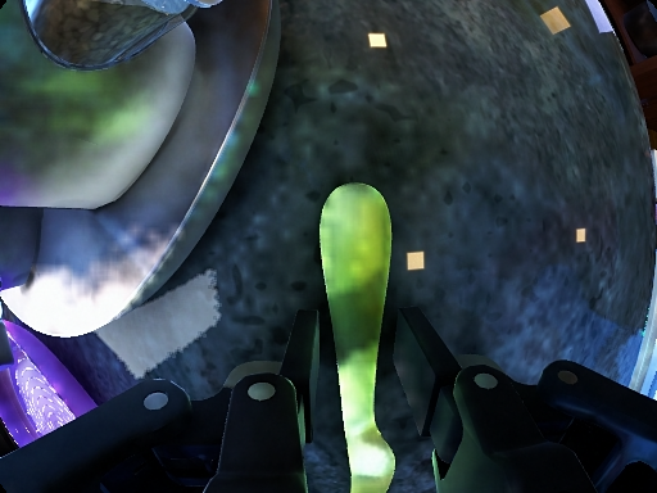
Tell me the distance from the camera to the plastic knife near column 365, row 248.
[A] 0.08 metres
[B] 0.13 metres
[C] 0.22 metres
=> A
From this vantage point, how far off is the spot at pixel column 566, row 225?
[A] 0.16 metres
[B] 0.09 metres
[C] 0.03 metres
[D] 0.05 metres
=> B
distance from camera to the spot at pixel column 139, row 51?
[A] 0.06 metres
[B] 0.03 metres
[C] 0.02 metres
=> B
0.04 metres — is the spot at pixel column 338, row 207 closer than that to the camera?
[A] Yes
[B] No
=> B
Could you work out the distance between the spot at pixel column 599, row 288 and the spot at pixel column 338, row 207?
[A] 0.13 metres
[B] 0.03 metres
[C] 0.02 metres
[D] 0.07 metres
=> A
